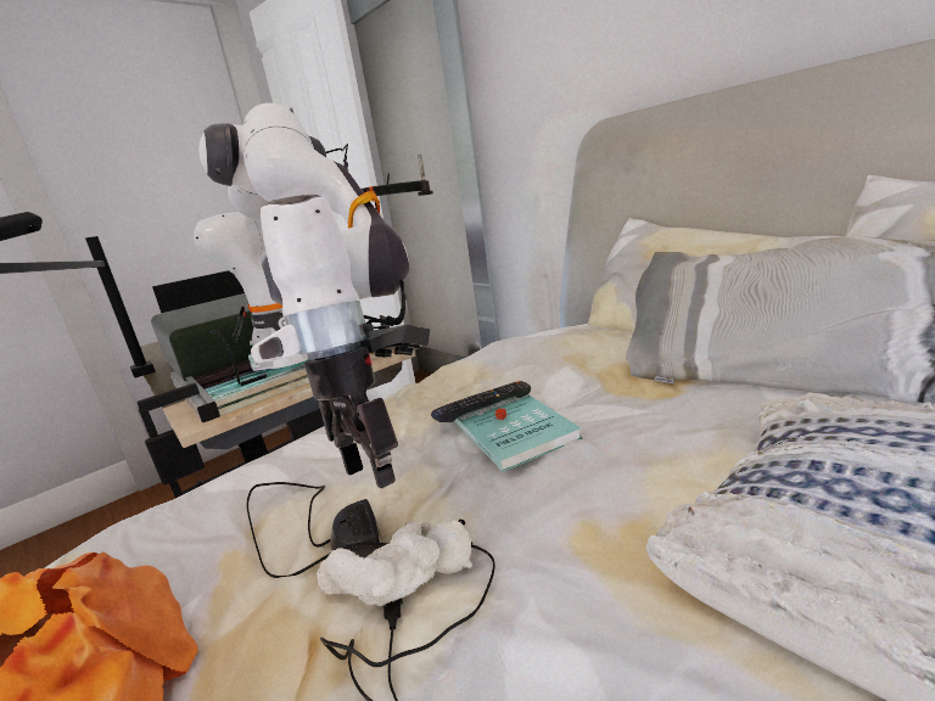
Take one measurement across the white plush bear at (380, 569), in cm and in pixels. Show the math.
Actual size ≈ 19.4 cm
Edge pixels: (322, 591), (469, 537)
Size in the image = √((469 - 322)² + (591 - 537)²) = 157 px
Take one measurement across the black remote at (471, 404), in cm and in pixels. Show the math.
Actual size ≈ 21.2 cm
Edge pixels: (433, 418), (529, 385)
Size in the image = √((529 - 433)² + (418 - 385)²) = 102 px
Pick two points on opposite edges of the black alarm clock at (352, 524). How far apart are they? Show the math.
Actual size ≈ 6.6 cm
Edge pixels: (331, 528), (376, 520)
Size in the image = √((376 - 331)² + (528 - 520)²) = 46 px
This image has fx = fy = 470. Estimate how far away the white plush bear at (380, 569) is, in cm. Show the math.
Depth = focal length · actual size / size in the image = 470 · 19.4 / 157 = 58.1 cm
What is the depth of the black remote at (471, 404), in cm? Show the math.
Depth = focal length · actual size / size in the image = 470 · 21.2 / 102 = 97.7 cm
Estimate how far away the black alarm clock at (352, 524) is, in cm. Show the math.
Depth = focal length · actual size / size in the image = 470 · 6.6 / 46 = 67.4 cm
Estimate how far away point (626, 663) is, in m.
0.47
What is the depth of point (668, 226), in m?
1.47
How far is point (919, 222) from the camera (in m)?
0.93
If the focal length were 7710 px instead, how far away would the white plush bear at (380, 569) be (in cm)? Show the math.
Depth = focal length · actual size / size in the image = 7710 · 19.4 / 157 = 952.7 cm
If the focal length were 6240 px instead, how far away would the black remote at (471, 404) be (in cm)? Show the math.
Depth = focal length · actual size / size in the image = 6240 · 21.2 / 102 = 1296.9 cm
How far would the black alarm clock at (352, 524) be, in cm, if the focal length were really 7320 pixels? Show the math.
Depth = focal length · actual size / size in the image = 7320 · 6.6 / 46 = 1050.3 cm
